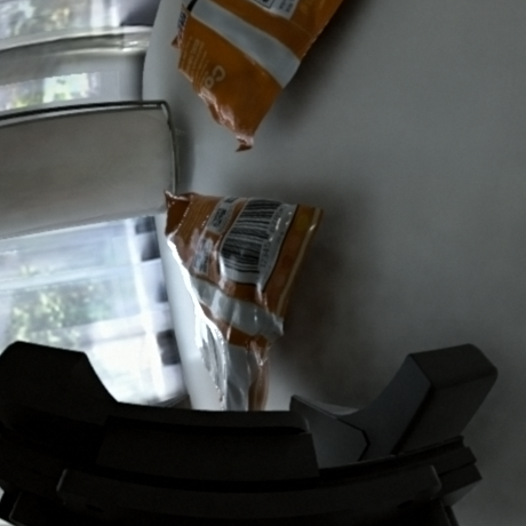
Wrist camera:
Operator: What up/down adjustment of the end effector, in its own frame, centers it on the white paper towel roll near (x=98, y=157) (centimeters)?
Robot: Around 11.5 centimeters up, I think.
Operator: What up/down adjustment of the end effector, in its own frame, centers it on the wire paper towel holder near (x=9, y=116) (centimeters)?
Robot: Around 17.2 centimeters up, I think.
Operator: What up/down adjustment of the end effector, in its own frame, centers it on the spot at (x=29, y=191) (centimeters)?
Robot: Around 9.3 centimeters up, I think.
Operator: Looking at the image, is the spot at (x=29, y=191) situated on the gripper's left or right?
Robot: It's left for the spot at (x=29, y=191).
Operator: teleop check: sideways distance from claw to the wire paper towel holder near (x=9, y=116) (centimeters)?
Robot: That's 24.3 centimeters left.
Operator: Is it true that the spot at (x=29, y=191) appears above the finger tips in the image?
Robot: Yes.
